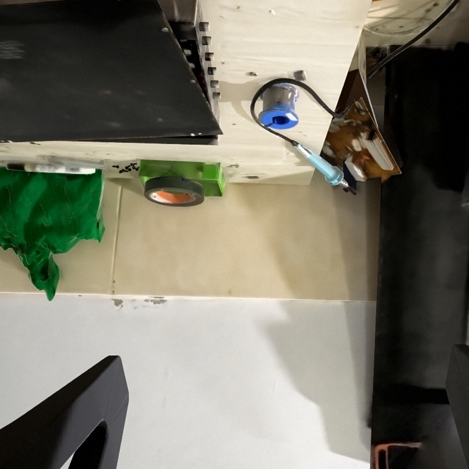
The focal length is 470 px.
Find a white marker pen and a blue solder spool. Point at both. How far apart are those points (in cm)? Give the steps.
White marker pen: at (17, 167), depth ~ 81.1 cm
Blue solder spool: at (281, 101), depth ~ 56.3 cm
Gap across the image ~ 45.6 cm
Depth gap = 81.1 - 56.3 = 24.8 cm
Total distance = sqrt(gap across the image**2 + depth gap**2) = sqrt(45.6**2 + 24.8**2) = 51.9 cm
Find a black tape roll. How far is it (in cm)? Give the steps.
Location: (156, 189)
Opposite edges: (144, 191), (204, 191)
Size in the image = 204 - 144 = 60 px
Physical size ~ 10.4 cm
Distance from the camera = focal length * physical size / size in the image = 470 * 10.4 / 60 = 81.5 cm
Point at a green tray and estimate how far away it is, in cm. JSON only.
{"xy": [205, 172], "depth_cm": 80.1}
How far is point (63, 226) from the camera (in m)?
0.818
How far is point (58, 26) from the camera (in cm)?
40.2
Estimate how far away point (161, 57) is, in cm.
44.2
